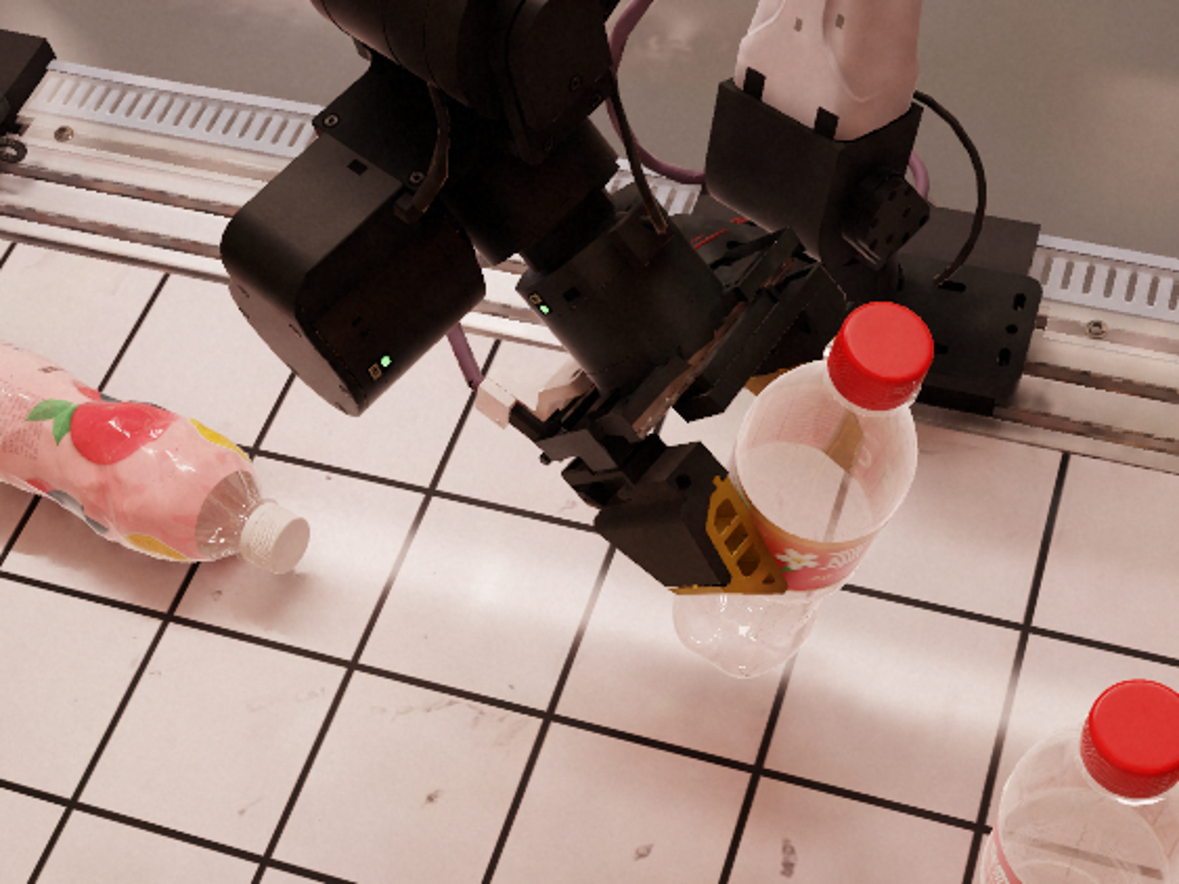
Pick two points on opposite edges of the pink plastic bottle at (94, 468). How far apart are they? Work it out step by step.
Physical size ≈ 6.1 cm
Opposite edges: (75, 514), (123, 400)
Size in the image = √((123 − 75)² + (514 − 400)²) = 124 px
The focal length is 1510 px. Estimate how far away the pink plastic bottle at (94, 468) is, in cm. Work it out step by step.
Distance = focal length × physical size / size in the image = 1510 × 6.1 / 124 = 74.3 cm
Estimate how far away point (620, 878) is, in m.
0.656
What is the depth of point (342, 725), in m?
0.703
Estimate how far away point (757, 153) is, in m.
0.639
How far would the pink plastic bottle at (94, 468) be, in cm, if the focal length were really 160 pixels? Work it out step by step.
Distance = focal length × physical size / size in the image = 160 × 6.1 / 124 = 7.9 cm
